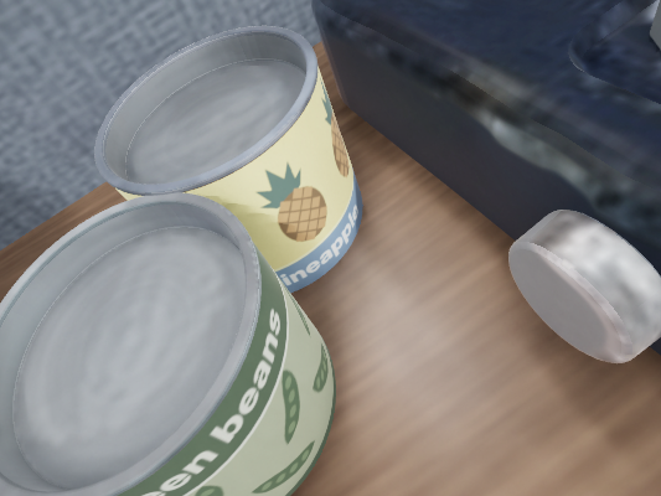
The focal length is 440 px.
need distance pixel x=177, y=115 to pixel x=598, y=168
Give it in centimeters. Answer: They're about 10.9 centimetres apart.
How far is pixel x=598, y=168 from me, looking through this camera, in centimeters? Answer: Approximately 8.2 centimetres.
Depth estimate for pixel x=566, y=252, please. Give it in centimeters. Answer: Somewhere near 7.9 centimetres.
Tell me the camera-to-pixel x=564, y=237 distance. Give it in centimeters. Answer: Its depth is about 8.1 centimetres.
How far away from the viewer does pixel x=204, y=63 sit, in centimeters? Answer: The camera is 13.7 centimetres from pixel x=204, y=63.
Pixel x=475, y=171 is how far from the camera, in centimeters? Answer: It's about 11.9 centimetres away.
